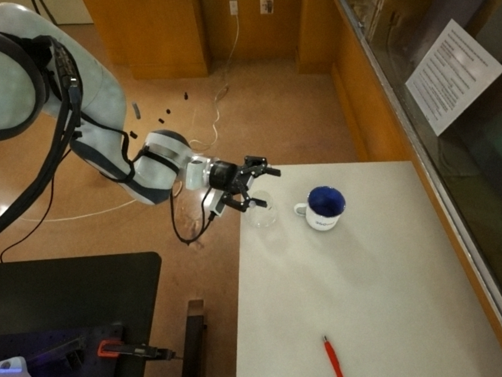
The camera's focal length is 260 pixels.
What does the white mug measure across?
3.9 inches
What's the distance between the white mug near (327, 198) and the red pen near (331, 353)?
14.7 inches
